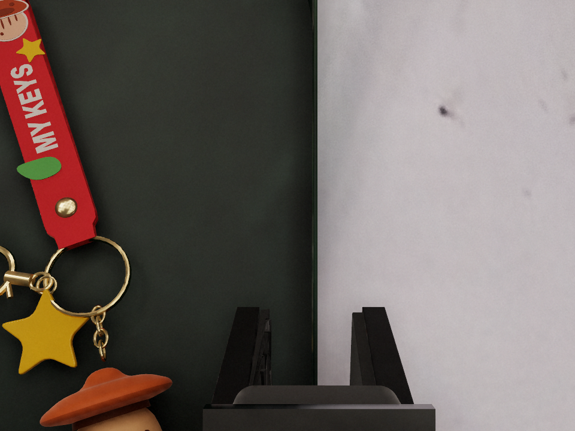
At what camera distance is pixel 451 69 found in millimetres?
231

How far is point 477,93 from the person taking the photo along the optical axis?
0.228 meters

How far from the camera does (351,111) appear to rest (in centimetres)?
22.7

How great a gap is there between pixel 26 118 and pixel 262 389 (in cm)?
17.3

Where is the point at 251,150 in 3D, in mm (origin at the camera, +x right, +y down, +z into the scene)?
(-14, -25, 221)

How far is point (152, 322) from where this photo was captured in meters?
0.204

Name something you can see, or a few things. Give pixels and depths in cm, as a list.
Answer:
- cowboy keychain (26,77): 22.0 cm

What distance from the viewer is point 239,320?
16.2cm

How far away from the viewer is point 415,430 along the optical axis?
0.221ft

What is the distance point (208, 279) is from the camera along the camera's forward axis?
8.18 inches

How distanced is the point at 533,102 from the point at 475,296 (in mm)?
81

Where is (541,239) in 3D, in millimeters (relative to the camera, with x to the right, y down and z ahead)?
(93, 9, 211)

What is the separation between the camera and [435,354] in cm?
20.0

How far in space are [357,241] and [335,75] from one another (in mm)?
68

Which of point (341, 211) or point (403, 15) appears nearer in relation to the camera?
point (341, 211)

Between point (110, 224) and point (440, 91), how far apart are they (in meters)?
0.136

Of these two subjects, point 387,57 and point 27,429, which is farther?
point 387,57
